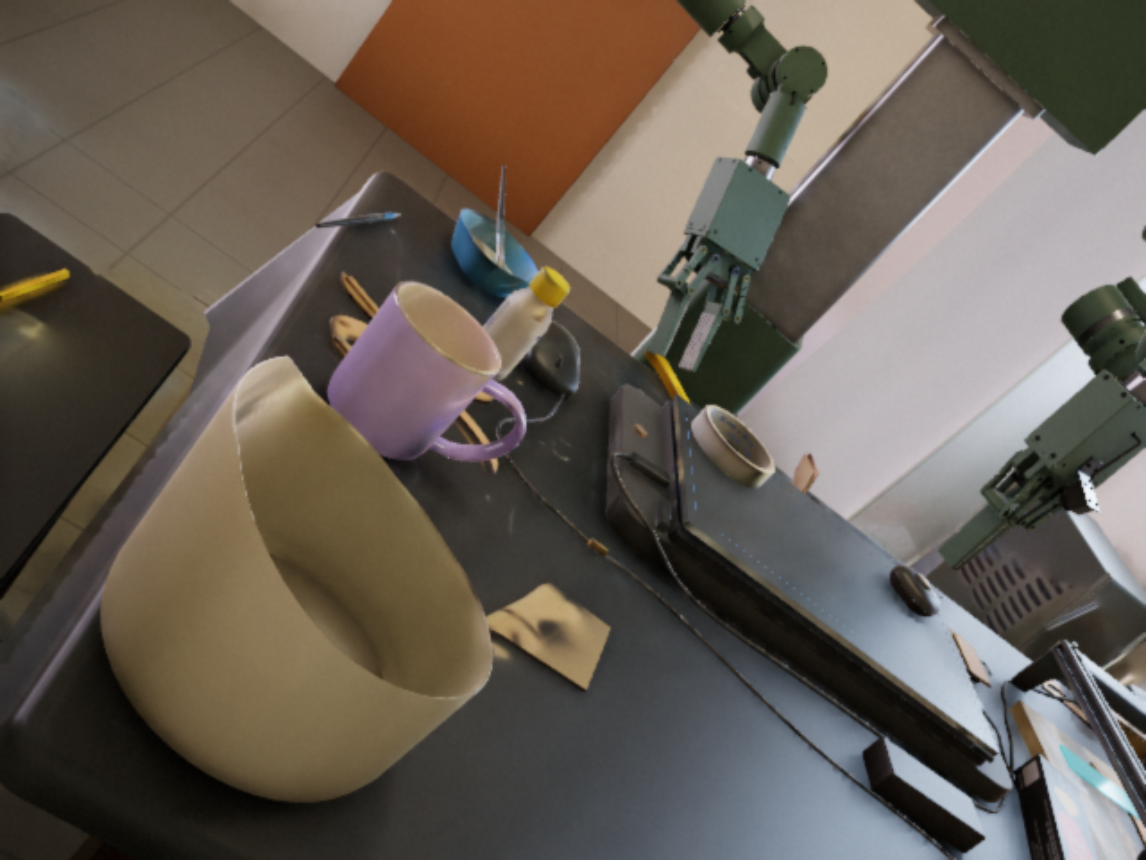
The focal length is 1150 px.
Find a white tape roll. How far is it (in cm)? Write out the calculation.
Location: (727, 461)
Endpoints: (699, 414), (765, 479)
Apparent size = √((765 - 699)² + (479 - 414)²) = 93 px
Real size ≈ 8.6 cm
Depth = focal length · real size / apparent size = 1150 · 8.6 / 93 = 106.3 cm
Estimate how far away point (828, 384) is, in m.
2.90
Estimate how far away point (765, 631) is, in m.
0.95
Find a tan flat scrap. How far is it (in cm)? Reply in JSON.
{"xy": [541, 638], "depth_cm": 73.6}
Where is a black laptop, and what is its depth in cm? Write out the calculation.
Location: (853, 629)
Endpoints: (664, 459), (984, 709)
Apparent size = √((984 - 664)² + (709 - 459)²) = 406 px
Real size ≈ 38.0 cm
Depth = focal length · real size / apparent size = 1150 · 38.0 / 406 = 107.6 cm
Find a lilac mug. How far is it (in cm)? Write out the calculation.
Location: (387, 362)
Endpoints: (360, 335), (512, 449)
Apparent size = √((512 - 360)² + (449 - 335)²) = 190 px
Real size ≈ 12.9 cm
Depth = focal length · real size / apparent size = 1150 · 12.9 / 190 = 78.1 cm
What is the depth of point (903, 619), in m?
1.09
